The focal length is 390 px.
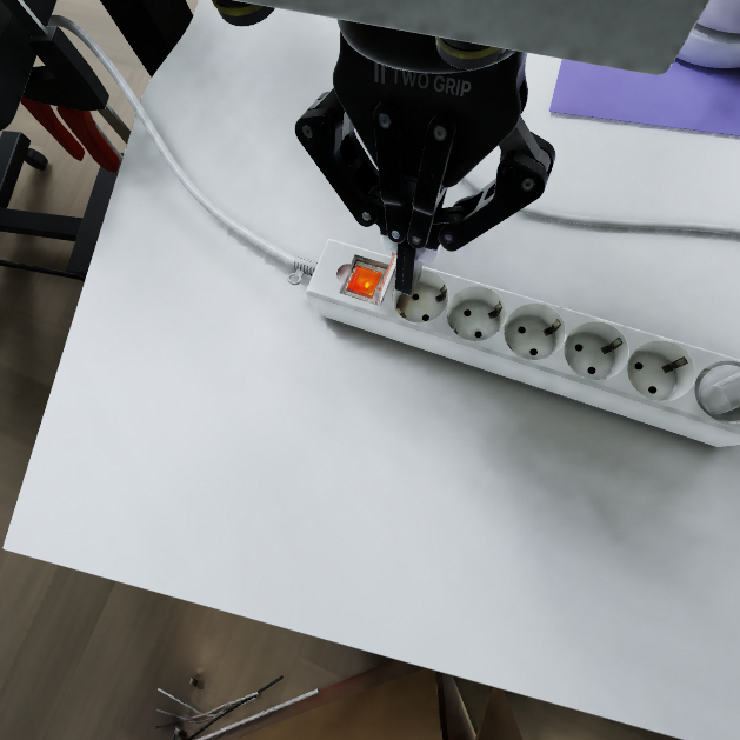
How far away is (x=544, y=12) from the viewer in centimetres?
8.2

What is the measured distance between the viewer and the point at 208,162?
0.412 metres

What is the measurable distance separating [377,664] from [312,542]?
0.826m

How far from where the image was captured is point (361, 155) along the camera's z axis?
23.6 centimetres

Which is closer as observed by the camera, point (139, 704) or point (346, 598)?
point (346, 598)

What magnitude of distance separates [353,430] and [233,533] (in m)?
0.130

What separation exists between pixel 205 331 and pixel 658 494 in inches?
15.23

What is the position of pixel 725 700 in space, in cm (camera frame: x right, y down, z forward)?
(23.7, 22.4, 21.9)

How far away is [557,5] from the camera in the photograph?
80 mm

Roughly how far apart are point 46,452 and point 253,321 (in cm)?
22.1

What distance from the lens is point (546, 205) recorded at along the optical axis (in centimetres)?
34.8

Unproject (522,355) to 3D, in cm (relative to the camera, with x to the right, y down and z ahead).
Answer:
(11.2, -0.3, 28.8)

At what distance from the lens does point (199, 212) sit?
1.303ft

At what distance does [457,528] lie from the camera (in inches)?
10.90

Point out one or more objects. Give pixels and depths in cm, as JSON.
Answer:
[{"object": "white power strip", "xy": [359, 299], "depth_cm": 30.5}]

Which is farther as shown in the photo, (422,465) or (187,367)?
(187,367)

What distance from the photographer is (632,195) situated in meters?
0.340

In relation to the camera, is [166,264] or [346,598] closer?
[346,598]
